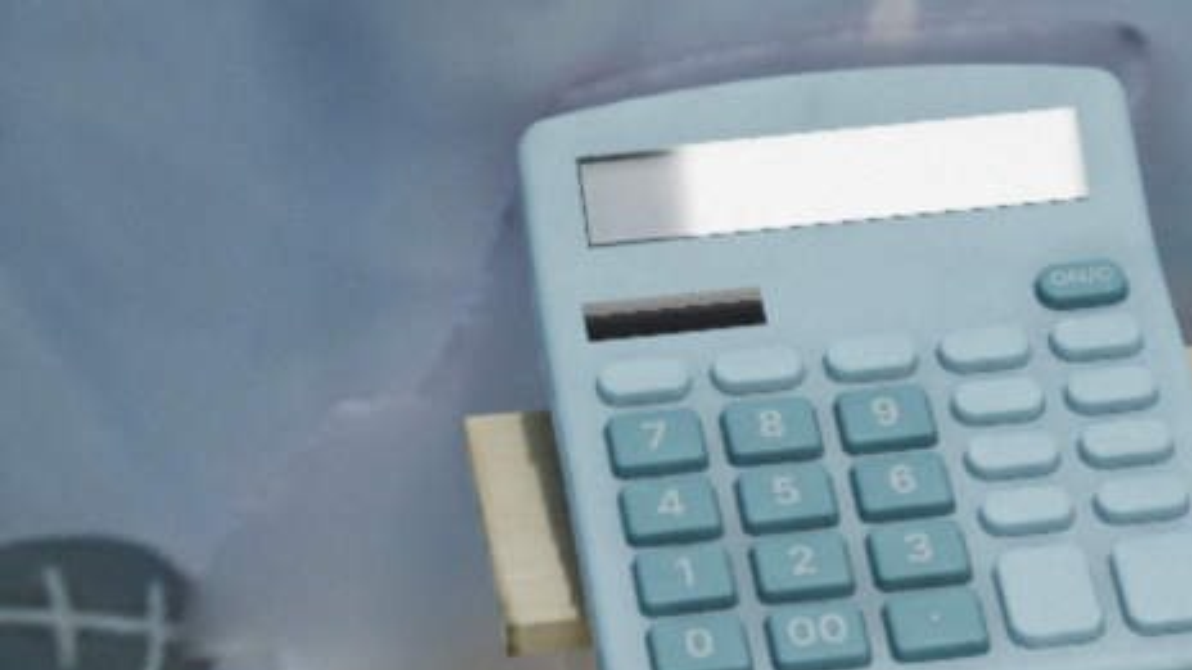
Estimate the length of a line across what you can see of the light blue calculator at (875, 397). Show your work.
True size ≈ 12.2 cm
Edges: (555, 438), (1189, 358)
Apparent size = √((1189 − 555)² + (438 − 358)²) = 639 px
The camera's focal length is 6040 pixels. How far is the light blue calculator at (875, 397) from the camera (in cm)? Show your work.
Distance from the camera = focal length × true size ÷ apparent size = 6040 × 12.2 ÷ 639 = 115.3 cm
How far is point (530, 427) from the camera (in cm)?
116.6
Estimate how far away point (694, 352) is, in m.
1.146
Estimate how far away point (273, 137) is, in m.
1.175
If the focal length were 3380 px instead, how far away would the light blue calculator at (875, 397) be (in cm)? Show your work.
Distance from the camera = focal length × true size ÷ apparent size = 3380 × 12.2 ÷ 639 = 64.5 cm
